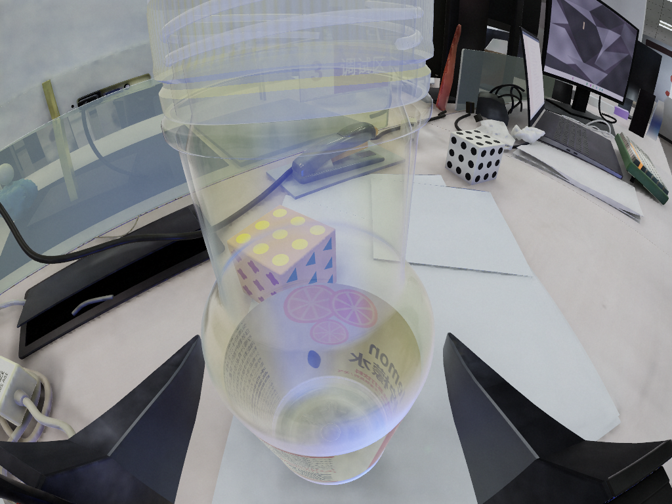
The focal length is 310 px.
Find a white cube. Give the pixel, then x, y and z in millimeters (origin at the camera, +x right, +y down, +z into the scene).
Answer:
(470, 147), at (177, -136, 361)

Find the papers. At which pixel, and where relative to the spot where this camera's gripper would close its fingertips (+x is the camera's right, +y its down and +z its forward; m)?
(615, 187), offset (0.545, -0.160, 0.310)

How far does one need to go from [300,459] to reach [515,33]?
129.0cm

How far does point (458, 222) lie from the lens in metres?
0.32

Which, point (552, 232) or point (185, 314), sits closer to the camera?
point (185, 314)

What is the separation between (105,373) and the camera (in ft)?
0.61

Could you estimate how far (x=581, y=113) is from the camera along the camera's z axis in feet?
2.77

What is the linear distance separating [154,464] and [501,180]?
0.48 meters

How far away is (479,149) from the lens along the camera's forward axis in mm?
349

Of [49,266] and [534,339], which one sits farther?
[49,266]

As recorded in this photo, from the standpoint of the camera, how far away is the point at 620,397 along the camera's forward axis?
154 mm

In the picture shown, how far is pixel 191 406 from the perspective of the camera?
0.284 ft

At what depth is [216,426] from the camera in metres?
0.17

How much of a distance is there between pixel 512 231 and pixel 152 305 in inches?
14.96

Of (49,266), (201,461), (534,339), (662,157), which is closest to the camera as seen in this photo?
(201,461)

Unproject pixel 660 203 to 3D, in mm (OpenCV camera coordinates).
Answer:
(698, -105, 390)

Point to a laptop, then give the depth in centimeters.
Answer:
(575, 142), 53.7 centimeters

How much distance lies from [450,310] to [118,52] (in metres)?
0.56

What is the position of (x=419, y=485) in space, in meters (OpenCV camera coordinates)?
(0.048, 0.135, 0.137)

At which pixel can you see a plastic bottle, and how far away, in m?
(333, 270), 0.041 m

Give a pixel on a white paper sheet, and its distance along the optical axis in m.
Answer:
[599,414], 0.147 m

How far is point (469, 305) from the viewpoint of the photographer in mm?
236
